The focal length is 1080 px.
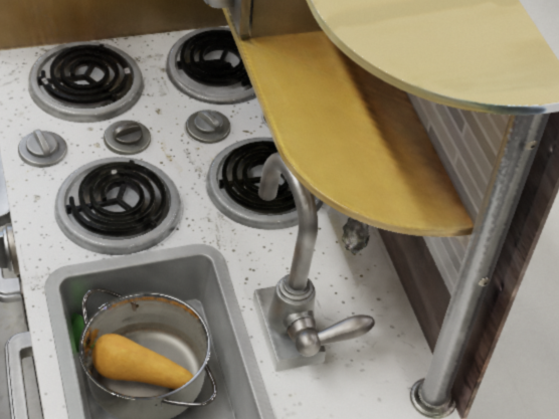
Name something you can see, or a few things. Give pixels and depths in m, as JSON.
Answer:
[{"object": "carrot plush toy", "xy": [147, 363], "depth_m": 1.093}, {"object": "tap spout", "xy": [271, 184], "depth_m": 1.031}, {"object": "tap lever", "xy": [308, 344], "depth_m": 1.022}]

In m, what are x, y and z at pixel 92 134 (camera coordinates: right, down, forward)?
(-0.215, -0.087, 1.255)

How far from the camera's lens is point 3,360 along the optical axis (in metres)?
1.706

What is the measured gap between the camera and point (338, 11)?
0.762m

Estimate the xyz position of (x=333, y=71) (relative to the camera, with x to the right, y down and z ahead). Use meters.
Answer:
(0.049, -0.126, 0.989)

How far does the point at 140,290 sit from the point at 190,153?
182 mm

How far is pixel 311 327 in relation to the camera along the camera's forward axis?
103.4 cm

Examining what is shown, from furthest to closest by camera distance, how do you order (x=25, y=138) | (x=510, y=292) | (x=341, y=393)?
1. (x=25, y=138)
2. (x=341, y=393)
3. (x=510, y=292)

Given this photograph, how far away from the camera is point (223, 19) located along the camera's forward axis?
1.394 m

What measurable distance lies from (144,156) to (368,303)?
315mm

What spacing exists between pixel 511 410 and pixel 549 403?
0.067 meters

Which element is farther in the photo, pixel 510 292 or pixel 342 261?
pixel 342 261

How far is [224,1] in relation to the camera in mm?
997

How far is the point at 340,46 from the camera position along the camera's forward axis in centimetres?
74.6

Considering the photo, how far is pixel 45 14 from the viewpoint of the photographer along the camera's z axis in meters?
1.314

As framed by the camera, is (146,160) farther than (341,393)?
Yes

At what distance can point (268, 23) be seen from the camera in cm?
100.4

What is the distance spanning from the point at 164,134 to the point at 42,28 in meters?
0.213
